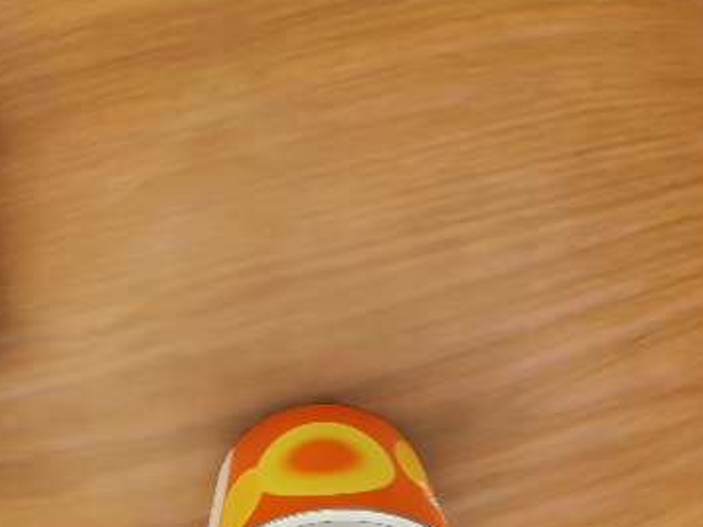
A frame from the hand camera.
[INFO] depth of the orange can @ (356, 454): 13.2 centimeters
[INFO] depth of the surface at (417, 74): 15.0 centimeters
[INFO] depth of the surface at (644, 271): 16.8 centimeters
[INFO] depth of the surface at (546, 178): 15.9 centimeters
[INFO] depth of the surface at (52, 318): 14.9 centimeters
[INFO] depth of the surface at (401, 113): 15.2 centimeters
